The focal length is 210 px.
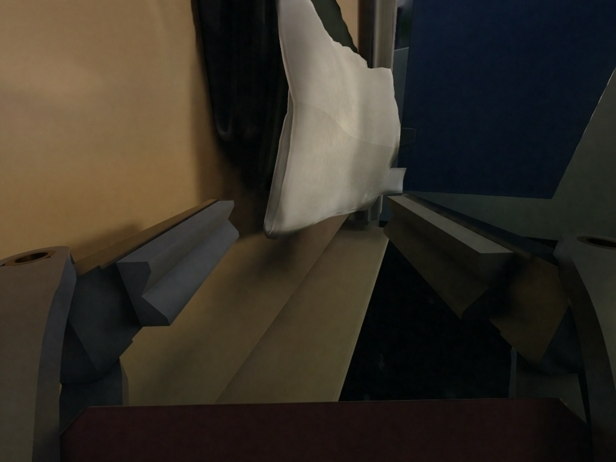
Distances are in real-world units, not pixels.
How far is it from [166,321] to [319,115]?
0.409 feet

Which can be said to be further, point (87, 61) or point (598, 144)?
point (598, 144)

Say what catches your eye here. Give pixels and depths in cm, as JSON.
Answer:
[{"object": "folded white towel", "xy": [318, 137], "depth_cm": 13.3}]

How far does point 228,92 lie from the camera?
16.1cm

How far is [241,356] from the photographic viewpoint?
233 millimetres

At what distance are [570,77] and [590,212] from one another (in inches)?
28.34

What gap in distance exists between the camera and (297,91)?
0.392ft

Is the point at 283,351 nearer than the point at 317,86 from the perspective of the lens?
No

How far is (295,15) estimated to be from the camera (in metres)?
0.119

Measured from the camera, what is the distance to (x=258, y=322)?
0.832ft

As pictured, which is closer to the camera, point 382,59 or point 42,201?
point 42,201

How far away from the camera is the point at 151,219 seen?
5.28 inches

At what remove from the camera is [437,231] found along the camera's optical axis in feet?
0.211

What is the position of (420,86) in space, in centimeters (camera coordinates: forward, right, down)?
(43.6, 22.9, -29.3)

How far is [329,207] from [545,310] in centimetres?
15.9

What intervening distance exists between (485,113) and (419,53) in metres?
0.173

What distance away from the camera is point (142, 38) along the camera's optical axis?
11.7 cm

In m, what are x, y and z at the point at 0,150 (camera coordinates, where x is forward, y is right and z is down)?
(0.083, -0.119, -0.031)
